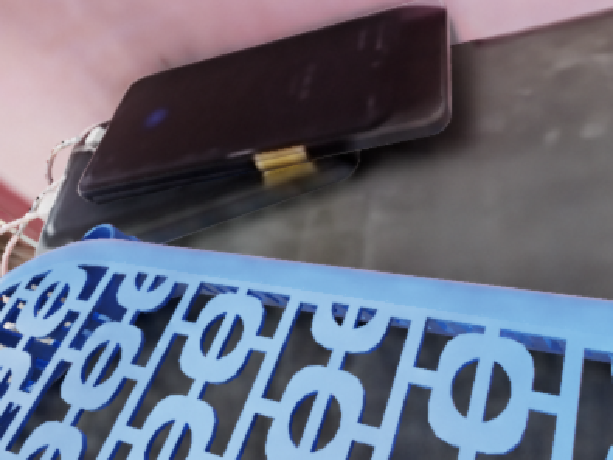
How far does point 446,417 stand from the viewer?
10.7 centimetres

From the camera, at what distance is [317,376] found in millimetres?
125

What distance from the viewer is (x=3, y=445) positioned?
15.8 centimetres

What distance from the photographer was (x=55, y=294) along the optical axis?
0.596 feet

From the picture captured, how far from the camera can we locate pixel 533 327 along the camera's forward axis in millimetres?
107

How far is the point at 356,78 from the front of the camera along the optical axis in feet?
0.754

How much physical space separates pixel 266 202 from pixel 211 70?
0.278ft

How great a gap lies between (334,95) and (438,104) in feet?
0.160

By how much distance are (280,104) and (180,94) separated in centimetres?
6.5

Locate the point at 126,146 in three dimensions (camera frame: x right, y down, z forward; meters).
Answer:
(-0.080, -0.041, 0.279)

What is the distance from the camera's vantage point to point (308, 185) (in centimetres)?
23.5

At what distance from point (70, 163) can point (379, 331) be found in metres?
0.236

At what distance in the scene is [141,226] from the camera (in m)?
0.256

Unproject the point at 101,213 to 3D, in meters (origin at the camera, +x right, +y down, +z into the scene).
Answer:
(-0.088, -0.010, 0.273)
